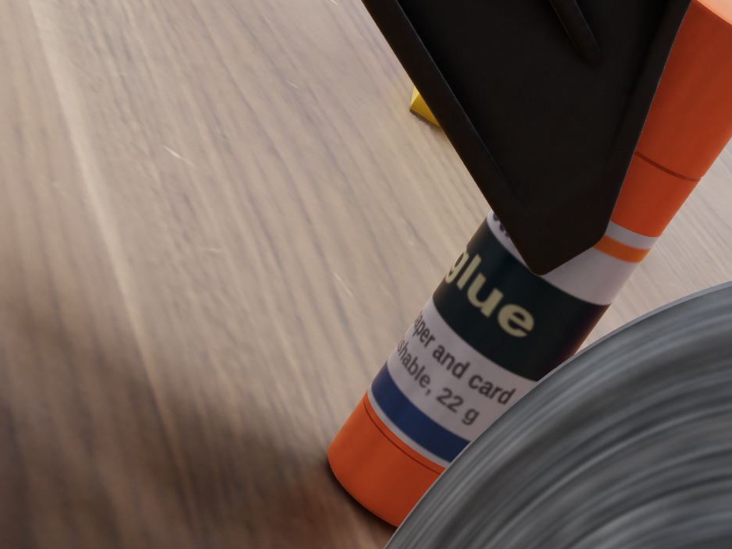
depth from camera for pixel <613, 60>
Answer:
0.353 m
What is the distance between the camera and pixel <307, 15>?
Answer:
0.665 m
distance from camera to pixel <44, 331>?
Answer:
0.409 m
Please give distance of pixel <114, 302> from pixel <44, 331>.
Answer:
0.028 m
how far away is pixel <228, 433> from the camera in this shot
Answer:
0.417 m
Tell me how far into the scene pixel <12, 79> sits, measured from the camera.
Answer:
0.498 m
